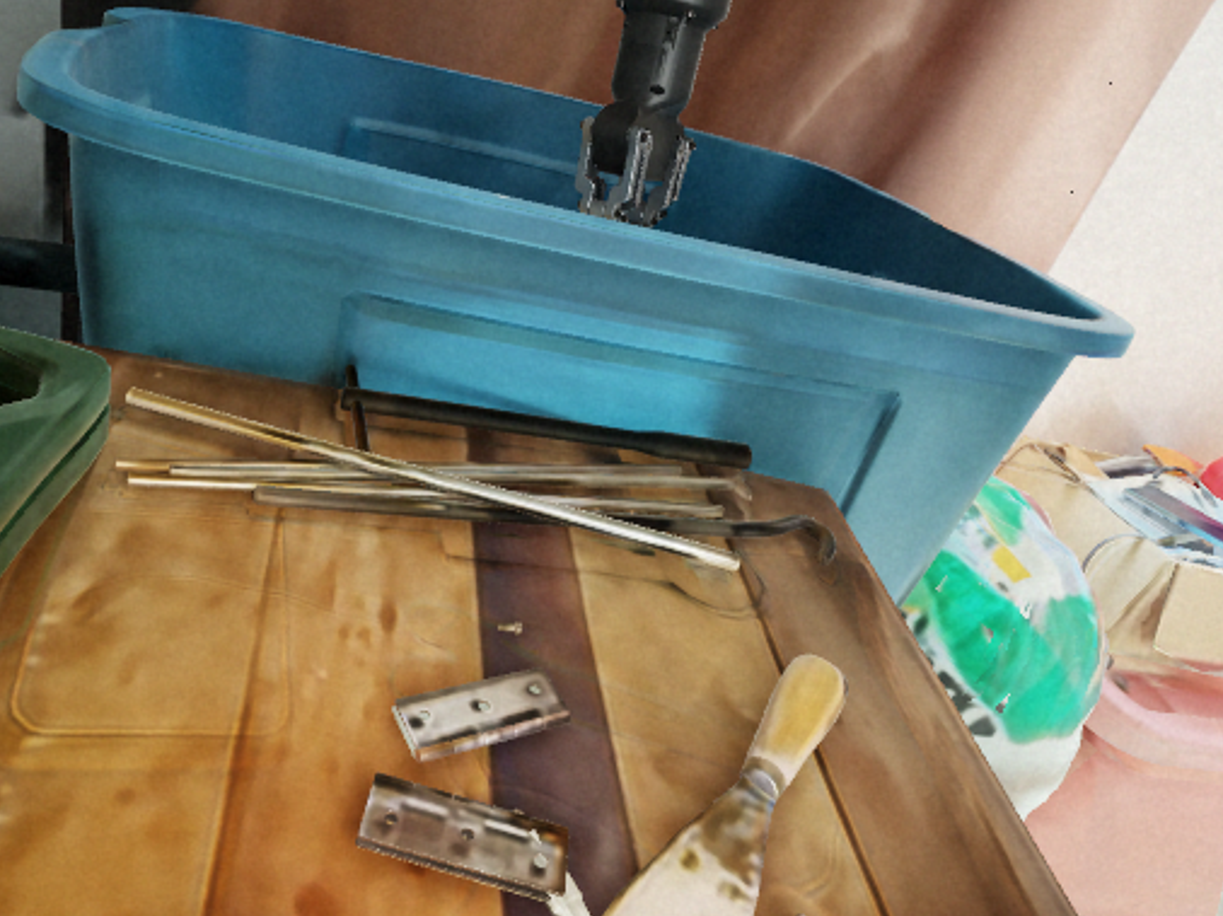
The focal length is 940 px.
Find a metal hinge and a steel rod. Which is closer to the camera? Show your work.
Metal hinge: pixel (511, 856), depth ≈ 28.9 cm
Steel rod: pixel (559, 511), depth ≈ 43.5 cm
Comparison: 28.9 < 43.5
Answer: metal hinge
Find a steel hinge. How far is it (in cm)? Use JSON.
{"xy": [501, 709], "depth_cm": 34.2}
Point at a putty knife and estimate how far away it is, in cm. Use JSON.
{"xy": [680, 897], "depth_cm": 30.5}
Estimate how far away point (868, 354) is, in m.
0.54
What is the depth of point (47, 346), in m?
0.38
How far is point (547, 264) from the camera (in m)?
0.47
